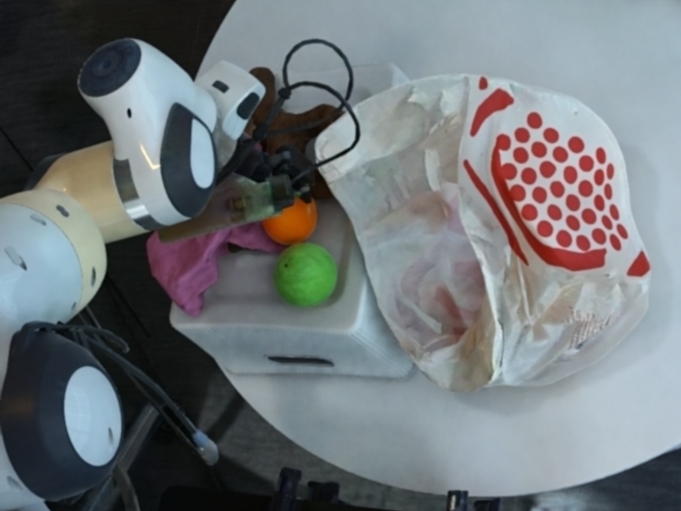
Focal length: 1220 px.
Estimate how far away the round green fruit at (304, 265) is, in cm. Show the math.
Real span ~ 7.6 cm
Edge pixels: (304, 243), (304, 307)
Span in pixels = 307 - 243 = 64 px
Depth = focal length * real span / span in pixels = 1220 * 7.6 / 64 = 144.9 cm
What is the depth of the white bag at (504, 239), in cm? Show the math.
Real span ~ 37.9 cm
Edge pixels: (432, 75), (564, 376)
Span in pixels = sqrt((564 - 432)**2 + (376 - 75)**2) = 329 px
Depth = focal length * real span / span in pixels = 1220 * 37.9 / 329 = 140.5 cm
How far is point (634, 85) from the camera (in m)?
1.579
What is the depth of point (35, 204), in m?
0.936
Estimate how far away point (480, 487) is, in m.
1.481
